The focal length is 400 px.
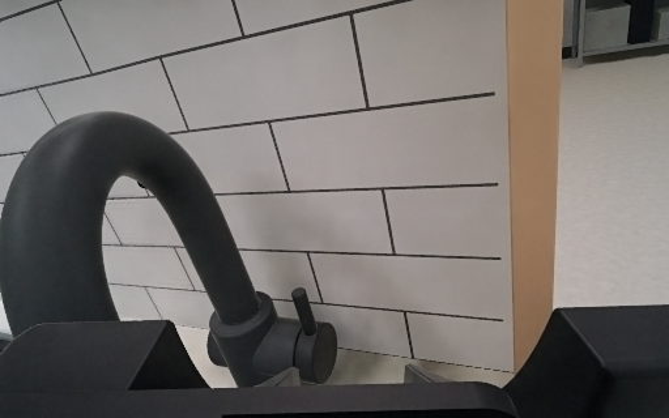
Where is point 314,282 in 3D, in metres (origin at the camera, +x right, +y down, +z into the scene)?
(-0.012, 0.043, 0.233)

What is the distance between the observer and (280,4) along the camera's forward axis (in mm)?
160

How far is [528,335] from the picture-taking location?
4.07 inches

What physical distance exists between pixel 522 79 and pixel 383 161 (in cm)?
10.4

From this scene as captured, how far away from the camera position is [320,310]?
242mm

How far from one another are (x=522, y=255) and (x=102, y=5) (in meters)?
0.211

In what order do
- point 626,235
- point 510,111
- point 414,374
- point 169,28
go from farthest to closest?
1. point 626,235
2. point 169,28
3. point 414,374
4. point 510,111

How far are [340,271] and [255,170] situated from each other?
0.233ft

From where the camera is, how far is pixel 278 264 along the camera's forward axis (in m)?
0.236

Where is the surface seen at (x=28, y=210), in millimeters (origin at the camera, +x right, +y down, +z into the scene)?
(-78, 1, 102)

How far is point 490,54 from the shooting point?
0.142 m

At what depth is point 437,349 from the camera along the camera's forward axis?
224 millimetres

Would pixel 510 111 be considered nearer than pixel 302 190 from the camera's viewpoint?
Yes

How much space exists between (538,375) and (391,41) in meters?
0.130

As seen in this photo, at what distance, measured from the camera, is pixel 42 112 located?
0.244 metres

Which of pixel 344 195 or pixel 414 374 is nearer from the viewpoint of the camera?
pixel 414 374

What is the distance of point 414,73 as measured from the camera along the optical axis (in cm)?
15.5
